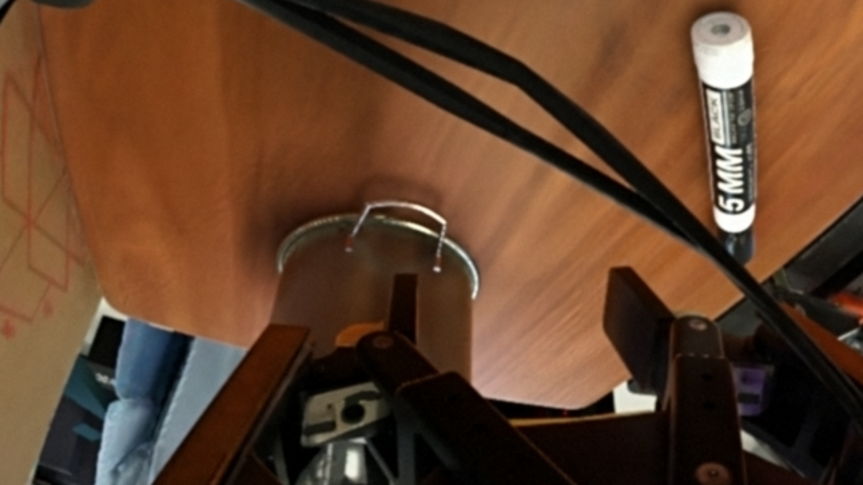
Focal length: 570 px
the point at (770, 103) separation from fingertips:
4.5 inches
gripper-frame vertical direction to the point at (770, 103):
up
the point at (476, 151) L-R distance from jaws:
0.3 inches to the left
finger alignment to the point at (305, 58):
2.5 inches to the left and 2.7 inches up
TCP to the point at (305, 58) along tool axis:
1.0 inches
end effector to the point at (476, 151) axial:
1.7 inches
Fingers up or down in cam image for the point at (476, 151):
up
